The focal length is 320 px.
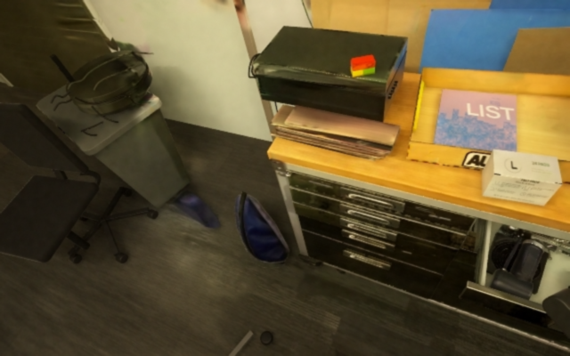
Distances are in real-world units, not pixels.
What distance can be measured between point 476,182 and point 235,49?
1519mm

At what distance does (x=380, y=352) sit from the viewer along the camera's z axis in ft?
4.895

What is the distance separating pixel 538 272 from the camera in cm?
83.4

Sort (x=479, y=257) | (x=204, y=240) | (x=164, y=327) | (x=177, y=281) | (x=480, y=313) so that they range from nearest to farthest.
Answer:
(x=479, y=257), (x=480, y=313), (x=164, y=327), (x=177, y=281), (x=204, y=240)

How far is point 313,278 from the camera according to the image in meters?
1.760

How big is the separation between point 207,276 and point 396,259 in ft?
3.602

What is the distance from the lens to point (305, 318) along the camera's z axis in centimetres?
164.1

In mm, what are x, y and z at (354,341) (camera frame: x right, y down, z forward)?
(332, 777, 1539)

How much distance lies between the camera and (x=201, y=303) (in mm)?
1776

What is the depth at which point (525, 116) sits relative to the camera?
0.969 metres

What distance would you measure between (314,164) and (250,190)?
1.254 meters

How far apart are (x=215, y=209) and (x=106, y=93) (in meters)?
0.932

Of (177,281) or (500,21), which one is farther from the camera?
(177,281)

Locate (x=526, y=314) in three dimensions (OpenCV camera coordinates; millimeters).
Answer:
(570, 322, 762)

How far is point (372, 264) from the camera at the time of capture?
4.515 ft

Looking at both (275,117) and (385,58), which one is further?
(275,117)

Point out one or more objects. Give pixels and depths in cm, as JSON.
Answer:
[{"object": "blue bag", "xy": [265, 240], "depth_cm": 170.7}, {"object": "dark rounded container", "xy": [111, 93], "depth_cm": 166.2}, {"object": "tall grey bin", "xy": [152, 141], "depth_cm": 191.6}, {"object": "drawer", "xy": [336, 205], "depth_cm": 112.5}, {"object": "flat rectangular sheet", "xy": [363, 133], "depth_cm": 94.9}]

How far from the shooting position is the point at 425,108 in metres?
1.059
